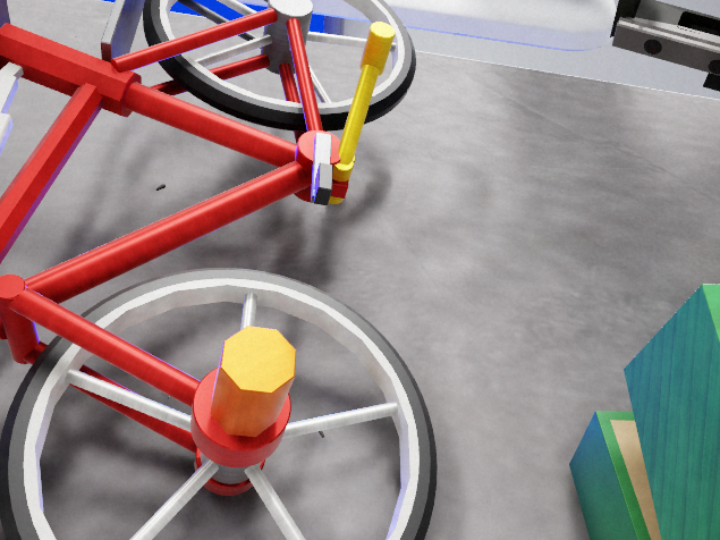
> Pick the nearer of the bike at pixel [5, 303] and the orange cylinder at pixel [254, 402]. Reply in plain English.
The orange cylinder is the nearer one.
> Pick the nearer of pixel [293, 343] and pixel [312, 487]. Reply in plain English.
Pixel [312, 487] is the nearer one.
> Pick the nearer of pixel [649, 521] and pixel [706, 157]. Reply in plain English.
Pixel [649, 521] is the nearer one.
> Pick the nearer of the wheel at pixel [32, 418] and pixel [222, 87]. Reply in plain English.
The wheel at pixel [32, 418] is the nearer one.
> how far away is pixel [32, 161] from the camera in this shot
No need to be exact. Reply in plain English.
About 0.20 meters.
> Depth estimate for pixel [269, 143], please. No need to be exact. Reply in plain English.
Roughly 0.22 meters.
